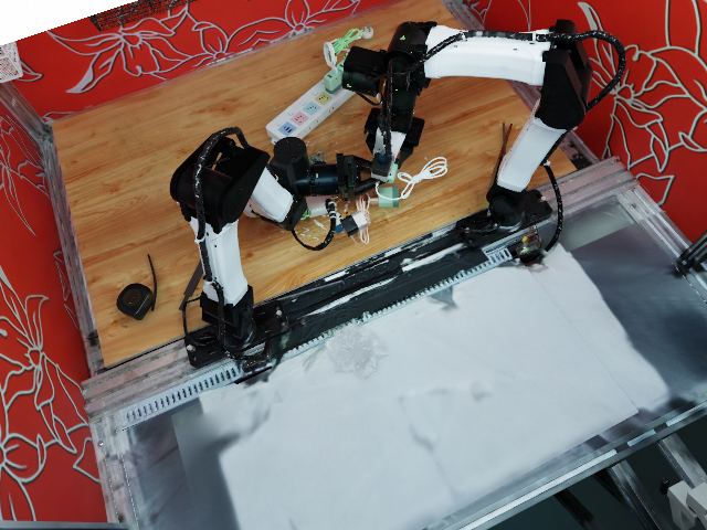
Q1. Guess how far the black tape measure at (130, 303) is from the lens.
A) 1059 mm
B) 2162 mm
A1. A) 1059 mm

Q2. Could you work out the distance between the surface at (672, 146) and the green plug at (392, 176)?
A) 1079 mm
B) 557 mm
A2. B) 557 mm

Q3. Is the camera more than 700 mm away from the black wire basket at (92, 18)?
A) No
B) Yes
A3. B) Yes

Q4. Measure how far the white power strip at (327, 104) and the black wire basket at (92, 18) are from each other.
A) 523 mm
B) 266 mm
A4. A) 523 mm

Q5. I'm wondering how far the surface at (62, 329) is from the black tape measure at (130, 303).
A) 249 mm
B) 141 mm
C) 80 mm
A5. B) 141 mm

